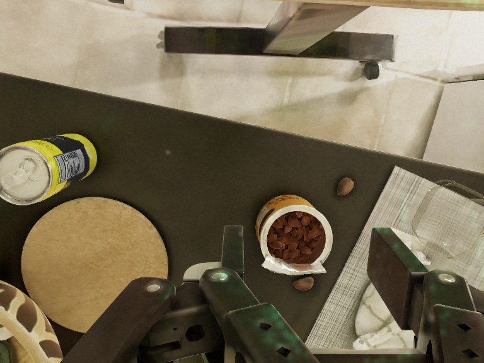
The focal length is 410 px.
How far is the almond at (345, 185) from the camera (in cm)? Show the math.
Real size: about 2.6 cm
Edges: (337, 194), (351, 179)
Apparent size = sqrt((351 - 337)^2 + (194 - 179)^2) = 21 px
Distance from the camera = focal length * real size / apparent size = 410 * 2.6 / 21 = 50.8 cm
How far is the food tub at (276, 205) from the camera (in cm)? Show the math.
Real size: about 9.9 cm
Edges: (293, 195), (293, 275)
Apparent size = 275 - 195 = 80 px
Distance from the camera = focal length * real size / apparent size = 410 * 9.9 / 80 = 50.7 cm
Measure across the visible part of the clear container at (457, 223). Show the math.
Real size: about 9.0 cm
Edges: (434, 253), (467, 187)
Apparent size = sqrt((467 - 434)^2 + (253 - 187)^2) = 74 px
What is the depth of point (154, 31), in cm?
119.2
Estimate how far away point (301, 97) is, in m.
1.251
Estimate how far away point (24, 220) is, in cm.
52.1
